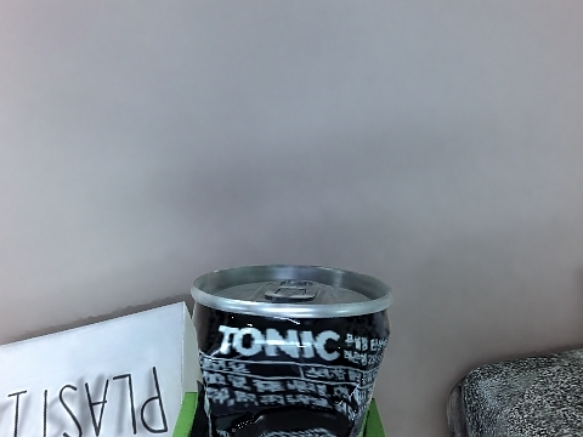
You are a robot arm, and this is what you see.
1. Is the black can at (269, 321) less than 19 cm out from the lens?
yes
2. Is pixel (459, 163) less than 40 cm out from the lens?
yes
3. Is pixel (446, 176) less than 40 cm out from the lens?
yes
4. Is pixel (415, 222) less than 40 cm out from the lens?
yes
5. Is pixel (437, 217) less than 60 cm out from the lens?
yes
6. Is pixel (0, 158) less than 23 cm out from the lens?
no
